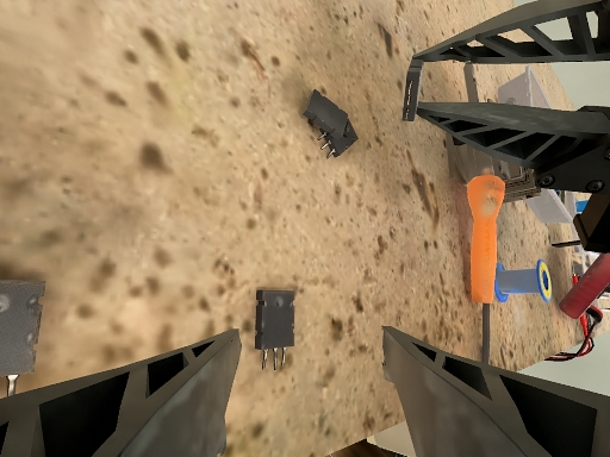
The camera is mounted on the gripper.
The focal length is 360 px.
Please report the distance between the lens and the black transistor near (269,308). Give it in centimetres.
Maybe 16.0 centimetres.

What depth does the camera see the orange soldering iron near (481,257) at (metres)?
Roughly 0.311 metres.

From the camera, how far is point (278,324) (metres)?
Looks like 0.162 metres.

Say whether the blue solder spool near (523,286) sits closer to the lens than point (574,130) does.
No.

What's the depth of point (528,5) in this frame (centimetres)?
Close to 13.6 centimetres.

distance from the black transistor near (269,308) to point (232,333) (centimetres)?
approx 9.5 centimetres

